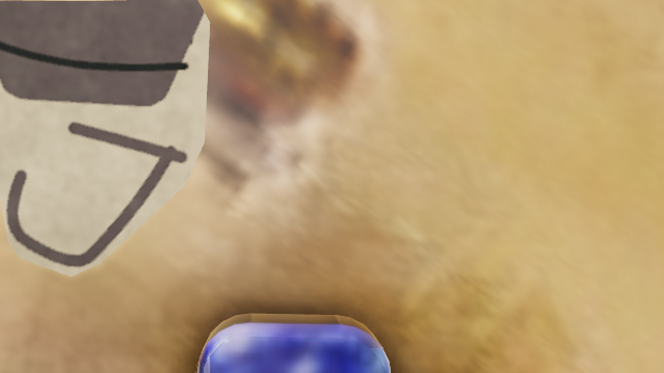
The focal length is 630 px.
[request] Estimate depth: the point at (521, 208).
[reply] I'd estimate 11.1 centimeters.
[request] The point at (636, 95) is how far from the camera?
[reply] Maybe 11.3 centimeters.
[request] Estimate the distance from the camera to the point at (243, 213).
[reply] Looks like 10.6 centimeters.
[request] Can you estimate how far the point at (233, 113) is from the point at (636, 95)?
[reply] Straight line: 6.9 centimeters.
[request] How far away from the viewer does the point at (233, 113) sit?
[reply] I'd estimate 10.6 centimeters.
